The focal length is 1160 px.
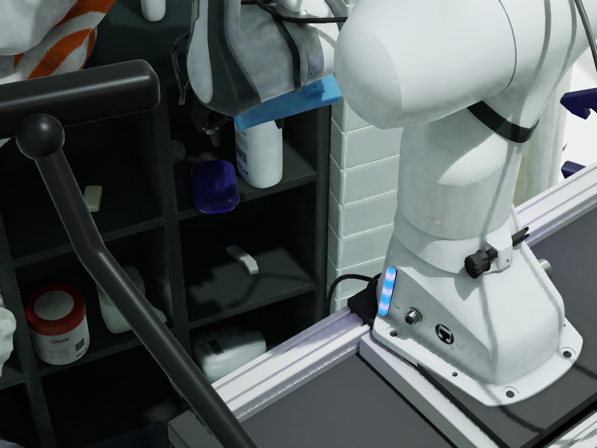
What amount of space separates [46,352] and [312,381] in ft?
2.596

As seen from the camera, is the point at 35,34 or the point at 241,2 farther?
the point at 35,34

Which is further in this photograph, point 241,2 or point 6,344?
point 6,344

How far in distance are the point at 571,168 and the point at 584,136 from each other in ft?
4.965

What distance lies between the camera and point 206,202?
1.742 metres

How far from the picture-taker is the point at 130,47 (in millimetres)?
1568

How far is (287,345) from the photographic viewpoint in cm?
117.1

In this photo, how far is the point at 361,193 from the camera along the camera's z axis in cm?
183.9

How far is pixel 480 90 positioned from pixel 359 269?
1.040 meters

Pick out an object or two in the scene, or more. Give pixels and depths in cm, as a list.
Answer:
- small bent block (250, 267): 200.5 cm

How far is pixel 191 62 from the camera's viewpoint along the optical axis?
1.241 metres

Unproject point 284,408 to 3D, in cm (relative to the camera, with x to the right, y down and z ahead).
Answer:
(-1.4, 18.2, 114.6)

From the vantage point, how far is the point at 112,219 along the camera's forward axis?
5.735 ft

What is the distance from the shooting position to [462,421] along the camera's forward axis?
1105 millimetres

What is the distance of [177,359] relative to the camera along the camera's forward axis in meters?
0.773

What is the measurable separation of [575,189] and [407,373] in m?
0.351

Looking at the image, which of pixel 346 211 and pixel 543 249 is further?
pixel 346 211

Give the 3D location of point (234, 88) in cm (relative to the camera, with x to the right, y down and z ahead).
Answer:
(-6.8, -14.2, 121.6)
